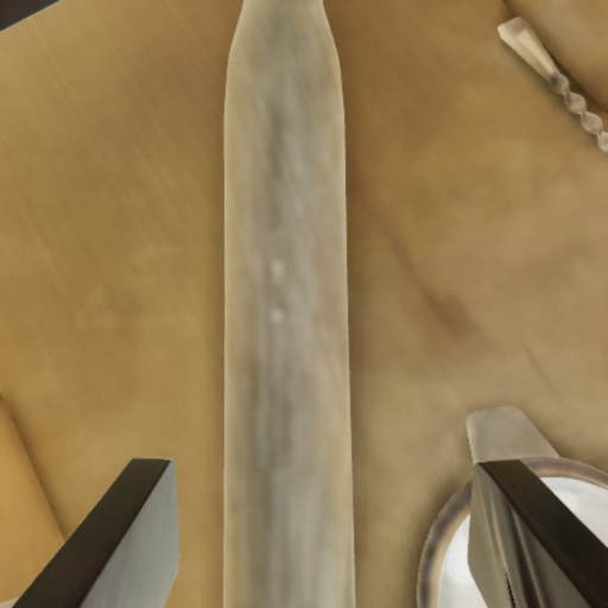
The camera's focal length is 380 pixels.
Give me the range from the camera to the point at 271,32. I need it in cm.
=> Approx. 11.1 cm
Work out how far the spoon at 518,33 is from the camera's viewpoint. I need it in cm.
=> Approx. 14.9 cm
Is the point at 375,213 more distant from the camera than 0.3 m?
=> Nope
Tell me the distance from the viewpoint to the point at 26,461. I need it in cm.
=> Approx. 12.6 cm
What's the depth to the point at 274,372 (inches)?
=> Approx. 3.6 in
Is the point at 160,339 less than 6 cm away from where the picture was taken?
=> Nope
